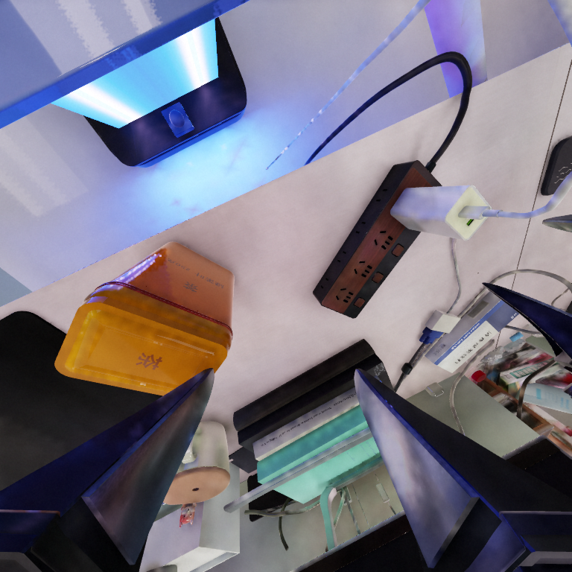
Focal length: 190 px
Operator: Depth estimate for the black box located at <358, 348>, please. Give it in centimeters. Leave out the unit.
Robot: 33.1
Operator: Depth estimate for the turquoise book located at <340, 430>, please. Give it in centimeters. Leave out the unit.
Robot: 29.3
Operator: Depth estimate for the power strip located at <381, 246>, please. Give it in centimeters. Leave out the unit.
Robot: 24.0
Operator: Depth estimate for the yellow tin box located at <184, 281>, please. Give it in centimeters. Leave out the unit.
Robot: 15.0
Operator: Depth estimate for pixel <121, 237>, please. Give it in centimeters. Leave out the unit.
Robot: 82.9
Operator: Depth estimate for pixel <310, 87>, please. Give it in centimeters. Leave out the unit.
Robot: 75.3
